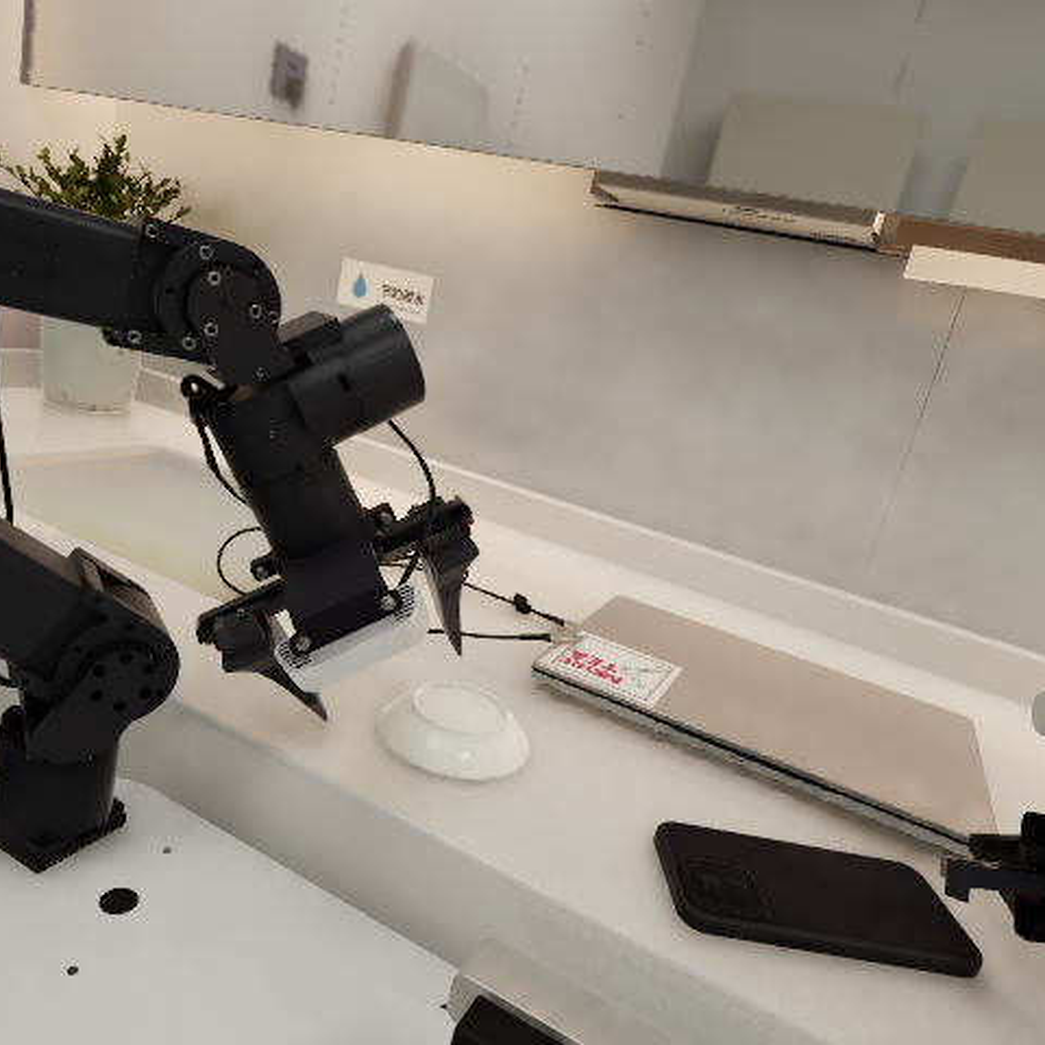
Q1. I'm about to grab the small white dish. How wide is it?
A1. The physical width of the small white dish comes out to 3.6 inches.

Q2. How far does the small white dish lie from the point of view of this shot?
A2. From where the picture was taken, the small white dish is about 20.3 inches away.

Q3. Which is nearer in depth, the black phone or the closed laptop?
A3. Of the black phone and the closed laptop, the shallower in depth is the black phone.

